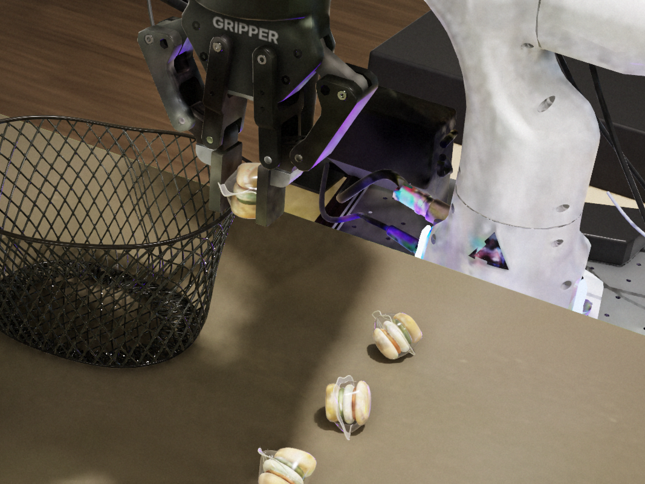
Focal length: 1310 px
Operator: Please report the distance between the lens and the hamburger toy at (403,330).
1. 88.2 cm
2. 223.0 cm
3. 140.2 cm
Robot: 1. 88.2 cm
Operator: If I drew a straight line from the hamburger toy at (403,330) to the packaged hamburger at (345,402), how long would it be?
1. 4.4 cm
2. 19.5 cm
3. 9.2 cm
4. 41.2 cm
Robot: 3. 9.2 cm
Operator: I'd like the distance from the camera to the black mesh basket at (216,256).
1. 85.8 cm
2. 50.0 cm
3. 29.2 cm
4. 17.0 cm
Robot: 1. 85.8 cm
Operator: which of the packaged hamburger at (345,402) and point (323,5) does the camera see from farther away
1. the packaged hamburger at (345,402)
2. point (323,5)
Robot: 1. the packaged hamburger at (345,402)
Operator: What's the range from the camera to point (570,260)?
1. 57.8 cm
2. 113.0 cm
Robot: 2. 113.0 cm
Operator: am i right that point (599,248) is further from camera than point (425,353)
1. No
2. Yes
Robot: 2. Yes
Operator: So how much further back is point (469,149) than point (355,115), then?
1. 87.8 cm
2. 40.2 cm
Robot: 2. 40.2 cm
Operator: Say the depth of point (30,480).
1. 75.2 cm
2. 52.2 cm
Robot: 1. 75.2 cm
